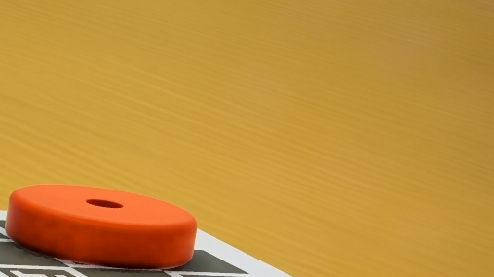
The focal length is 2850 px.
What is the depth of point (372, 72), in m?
0.869
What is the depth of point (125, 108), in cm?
77.8
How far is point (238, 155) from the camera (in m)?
0.726
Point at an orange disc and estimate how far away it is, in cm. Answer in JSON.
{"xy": [136, 227], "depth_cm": 55.1}
